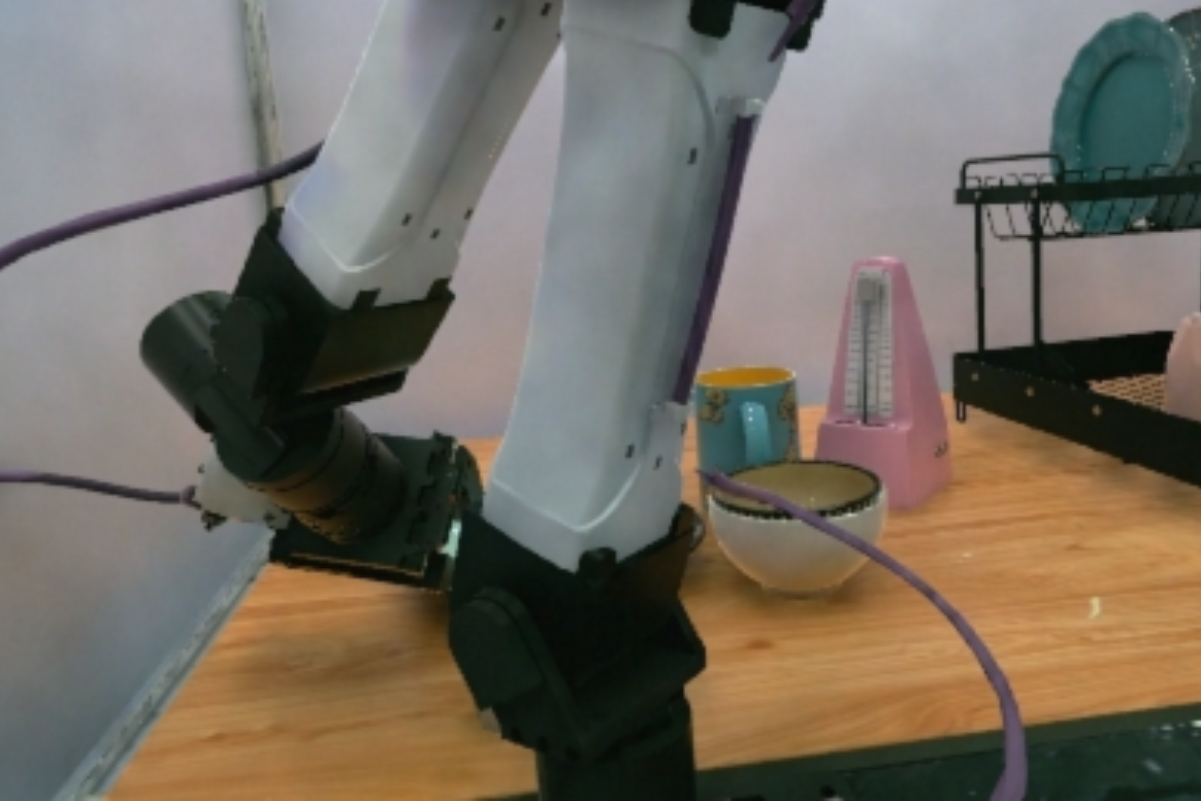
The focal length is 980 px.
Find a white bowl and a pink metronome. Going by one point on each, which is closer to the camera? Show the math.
White bowl: pixel (806, 573), depth ≈ 60.9 cm
Pink metronome: pixel (886, 354), depth ≈ 80.8 cm
Compare the depths: 60.9 < 80.8
Closer: white bowl
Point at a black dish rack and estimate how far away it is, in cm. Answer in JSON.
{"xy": [1134, 434], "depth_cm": 77.9}
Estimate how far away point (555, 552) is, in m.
0.340
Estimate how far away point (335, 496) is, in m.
0.476
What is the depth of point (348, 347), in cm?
40.8
